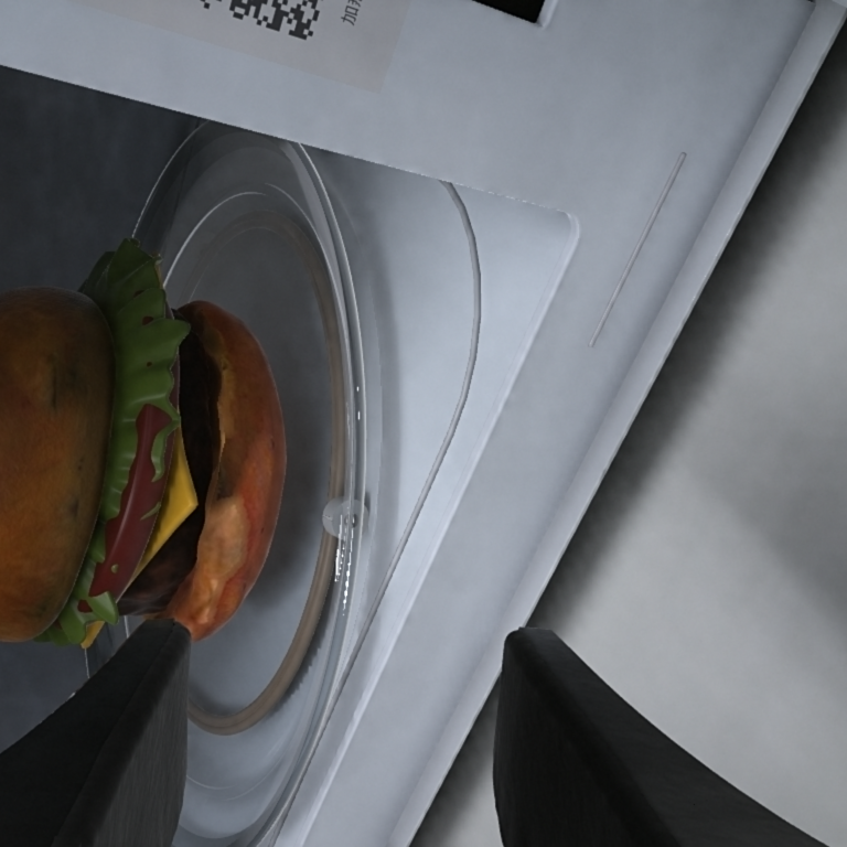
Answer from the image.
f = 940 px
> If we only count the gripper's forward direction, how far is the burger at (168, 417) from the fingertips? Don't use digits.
One hundred twenty-one millimetres
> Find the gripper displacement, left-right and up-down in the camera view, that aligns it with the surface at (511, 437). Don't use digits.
Right by thirty-six millimetres, up by seven millimetres
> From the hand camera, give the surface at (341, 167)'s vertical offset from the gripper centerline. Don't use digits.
Up by fifty-five millimetres
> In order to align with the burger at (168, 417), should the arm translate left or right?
Left
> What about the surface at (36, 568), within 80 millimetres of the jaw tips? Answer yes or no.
No
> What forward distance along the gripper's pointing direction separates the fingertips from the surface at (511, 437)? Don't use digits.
Seventy-eight millimetres
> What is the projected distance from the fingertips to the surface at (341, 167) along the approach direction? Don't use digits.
One hundred sixty-eight millimetres
